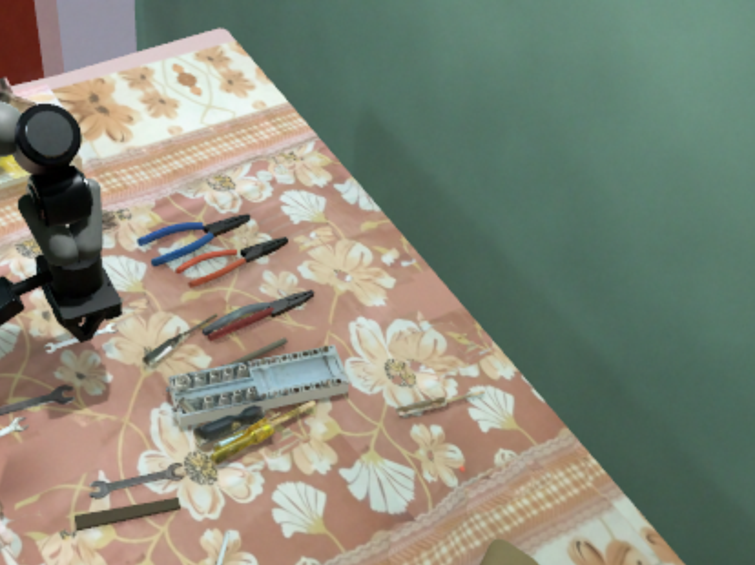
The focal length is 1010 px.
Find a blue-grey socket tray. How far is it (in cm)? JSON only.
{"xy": [299, 372], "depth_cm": 121.9}
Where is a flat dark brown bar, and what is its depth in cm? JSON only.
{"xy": [148, 511], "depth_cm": 108.5}
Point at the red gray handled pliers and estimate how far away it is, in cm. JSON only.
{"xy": [290, 301], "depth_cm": 129.1}
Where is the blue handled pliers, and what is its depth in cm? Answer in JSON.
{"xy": [210, 228], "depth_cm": 135.4}
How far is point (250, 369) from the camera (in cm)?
120.0
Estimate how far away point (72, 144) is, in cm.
100.9
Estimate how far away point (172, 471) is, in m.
1.121
